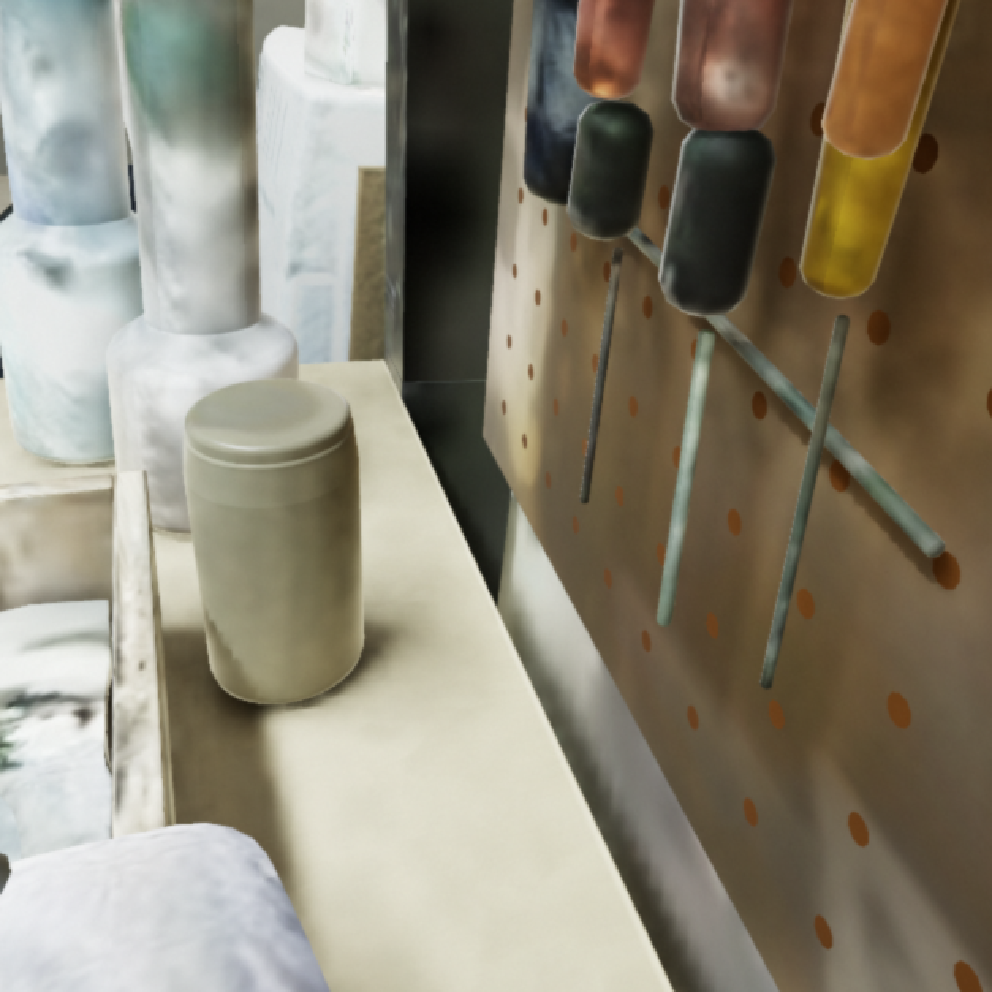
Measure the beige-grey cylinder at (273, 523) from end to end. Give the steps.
Actual span ≈ 6.8 cm
Opposite edges: (267, 378), (282, 703)
Span in the image = √((282 - 267)² + (703 - 378)²) = 325 px
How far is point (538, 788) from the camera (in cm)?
18.3
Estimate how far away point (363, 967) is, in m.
0.147
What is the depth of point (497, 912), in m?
0.158
